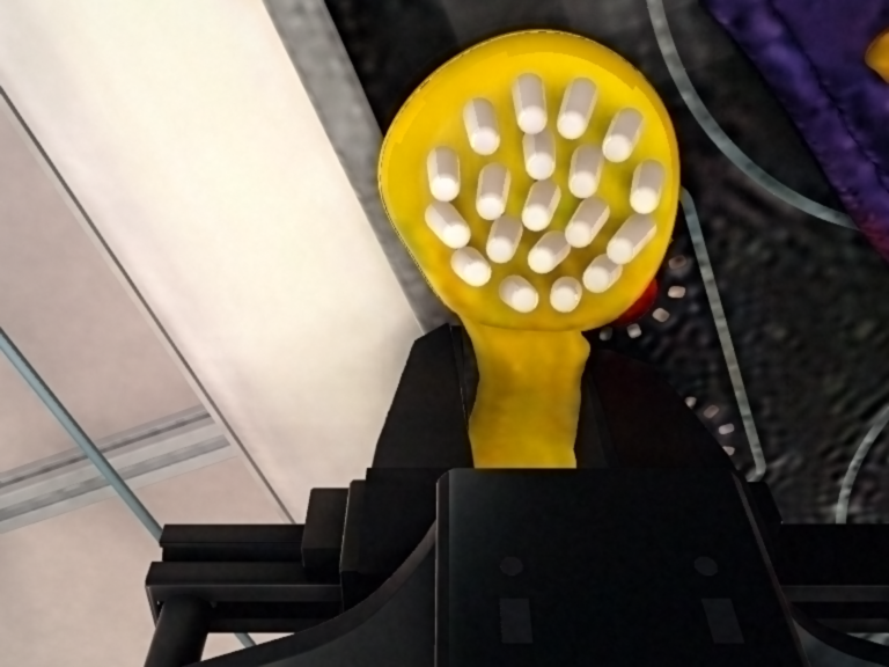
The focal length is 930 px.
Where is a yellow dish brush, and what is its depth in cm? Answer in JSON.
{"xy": [523, 146], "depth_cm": 12.4}
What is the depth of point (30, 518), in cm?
84.5
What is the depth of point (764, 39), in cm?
12.5
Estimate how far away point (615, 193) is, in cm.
13.0
